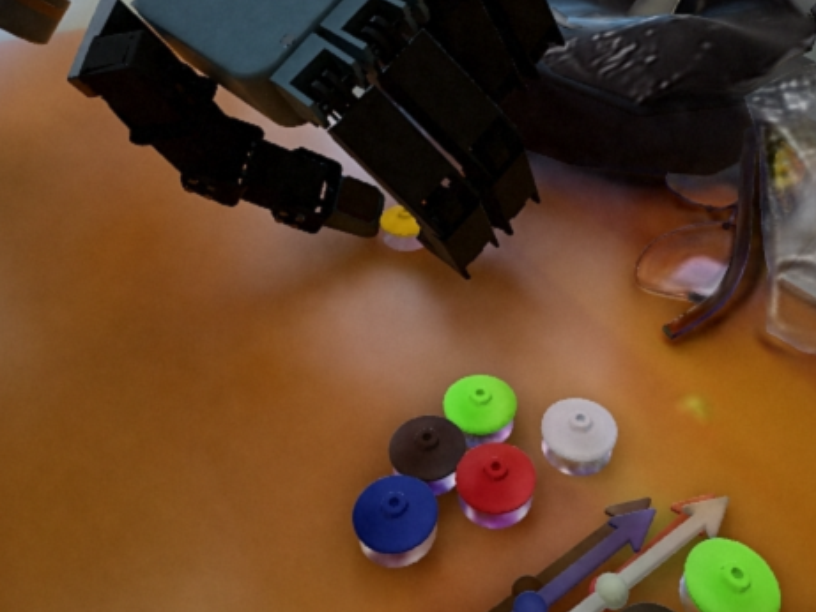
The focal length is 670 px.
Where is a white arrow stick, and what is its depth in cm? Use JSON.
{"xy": [712, 515], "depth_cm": 19.9}
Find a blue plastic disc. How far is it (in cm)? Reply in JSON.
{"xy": [404, 506], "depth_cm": 19.0}
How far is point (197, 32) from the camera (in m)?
0.238
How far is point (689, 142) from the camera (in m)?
0.338
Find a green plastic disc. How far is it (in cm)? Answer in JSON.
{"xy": [469, 411], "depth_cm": 22.1}
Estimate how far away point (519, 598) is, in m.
0.179
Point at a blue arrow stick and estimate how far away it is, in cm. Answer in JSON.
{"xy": [631, 529], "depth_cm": 19.5}
